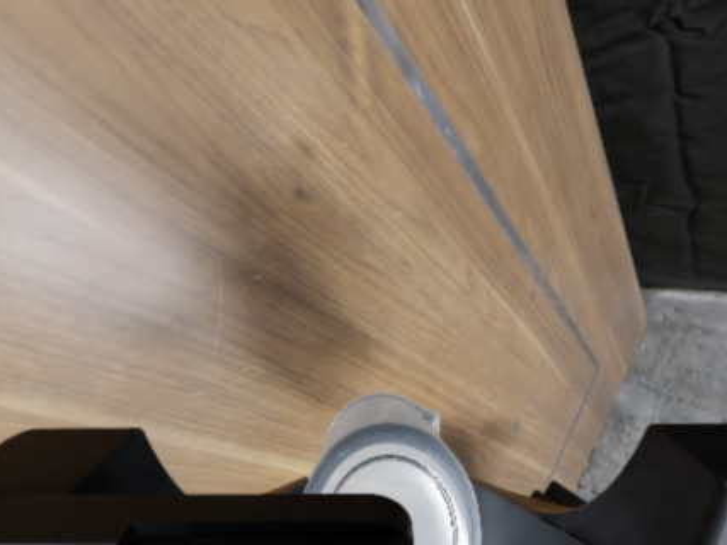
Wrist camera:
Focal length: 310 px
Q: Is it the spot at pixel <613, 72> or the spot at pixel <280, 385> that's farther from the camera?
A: the spot at pixel <613, 72>
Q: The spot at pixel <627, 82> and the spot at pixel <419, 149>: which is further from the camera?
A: the spot at pixel <627, 82>
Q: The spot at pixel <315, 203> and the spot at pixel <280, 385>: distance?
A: around 0.156 m
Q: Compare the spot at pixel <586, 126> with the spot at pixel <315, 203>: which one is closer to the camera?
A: the spot at pixel <315, 203>
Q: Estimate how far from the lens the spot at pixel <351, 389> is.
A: around 0.309 m
